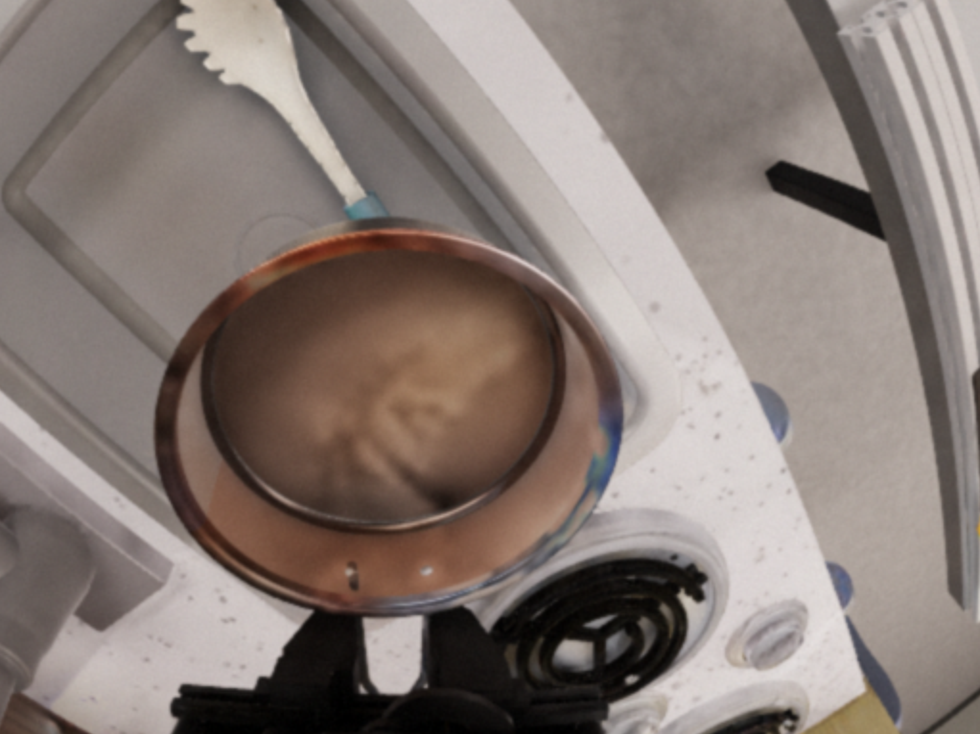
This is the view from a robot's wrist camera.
The off-center distance of the stove knob at pixel (779, 641) from the gripper centerline is 8.2 inches right.
The off-center distance of the teal-handled utensil at pixel (240, 41) from the gripper centerline is 2.3 inches left.
In image space, the end effector points at the teal-handled utensil at pixel (240, 41) after moving up.
The forward distance from the fingertips along the gripper's axis to the stove knob at pixel (779, 641) is 4.4 inches.
Aligning the fingers with the stove knob at pixel (779, 641), as seen in the wrist camera, takes a vertical move of 3.0 inches down.
